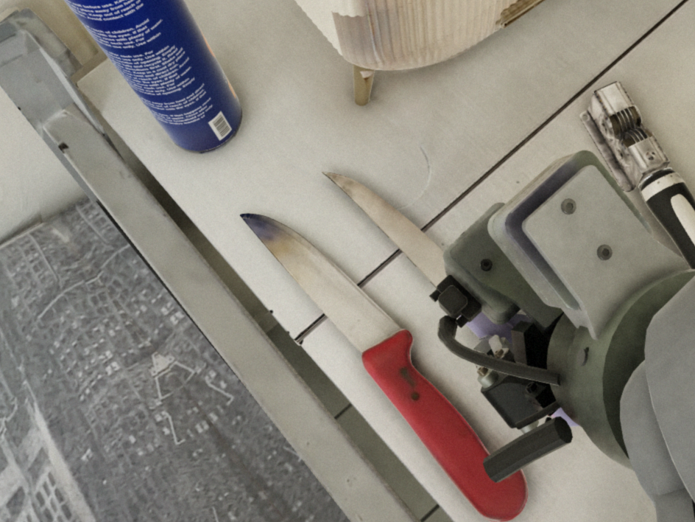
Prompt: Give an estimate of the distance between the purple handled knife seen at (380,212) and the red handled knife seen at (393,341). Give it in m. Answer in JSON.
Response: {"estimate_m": 0.090}

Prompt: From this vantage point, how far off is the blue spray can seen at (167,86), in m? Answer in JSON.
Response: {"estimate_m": 0.513}

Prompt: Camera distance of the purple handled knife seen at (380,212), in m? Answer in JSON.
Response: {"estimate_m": 0.557}

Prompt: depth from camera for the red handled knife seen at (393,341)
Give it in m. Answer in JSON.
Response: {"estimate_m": 0.527}

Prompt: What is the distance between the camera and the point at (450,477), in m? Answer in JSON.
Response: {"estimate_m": 0.495}

